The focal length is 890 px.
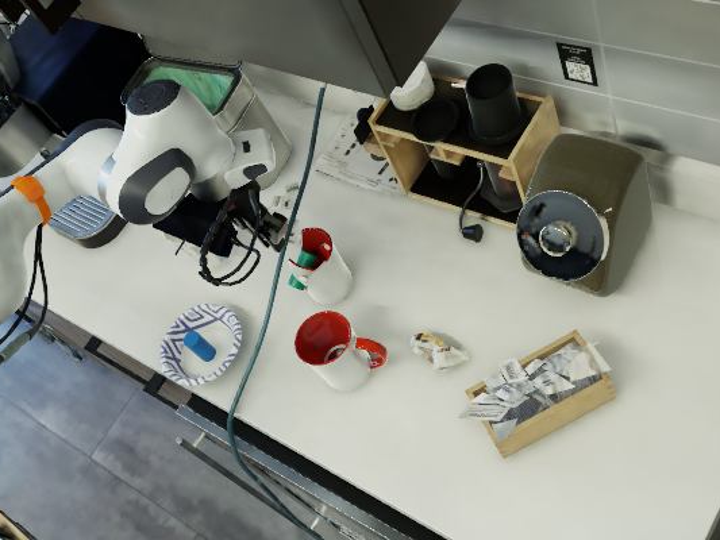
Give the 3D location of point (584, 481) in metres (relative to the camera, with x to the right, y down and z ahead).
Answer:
(0.296, 0.279, 1.180)

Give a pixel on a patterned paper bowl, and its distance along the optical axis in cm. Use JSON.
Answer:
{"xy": [187, 366], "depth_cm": 150.2}

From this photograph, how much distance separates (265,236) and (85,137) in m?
0.300

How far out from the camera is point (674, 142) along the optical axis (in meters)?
1.245

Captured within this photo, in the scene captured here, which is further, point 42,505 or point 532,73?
point 42,505

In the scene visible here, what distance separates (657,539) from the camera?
1114 mm

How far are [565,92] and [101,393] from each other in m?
1.861

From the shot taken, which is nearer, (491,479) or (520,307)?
(491,479)

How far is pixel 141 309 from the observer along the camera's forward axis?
1606mm

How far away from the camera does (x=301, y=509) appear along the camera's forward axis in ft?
7.377

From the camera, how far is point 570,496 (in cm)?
117.7

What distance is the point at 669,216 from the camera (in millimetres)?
1335

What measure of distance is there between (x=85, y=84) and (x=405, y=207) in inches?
23.73

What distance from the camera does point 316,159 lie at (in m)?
1.633

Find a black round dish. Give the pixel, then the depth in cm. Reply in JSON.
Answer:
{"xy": [435, 130], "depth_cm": 132.0}

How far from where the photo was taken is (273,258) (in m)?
1.559

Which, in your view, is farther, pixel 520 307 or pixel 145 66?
pixel 145 66

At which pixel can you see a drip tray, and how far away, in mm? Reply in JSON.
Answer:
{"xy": [103, 239], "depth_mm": 1710}

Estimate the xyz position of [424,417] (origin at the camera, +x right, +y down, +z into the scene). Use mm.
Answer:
(95, 217, 1305)

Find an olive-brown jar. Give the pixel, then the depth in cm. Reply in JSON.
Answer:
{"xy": [626, 176], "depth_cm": 118.0}

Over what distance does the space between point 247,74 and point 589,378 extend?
947mm
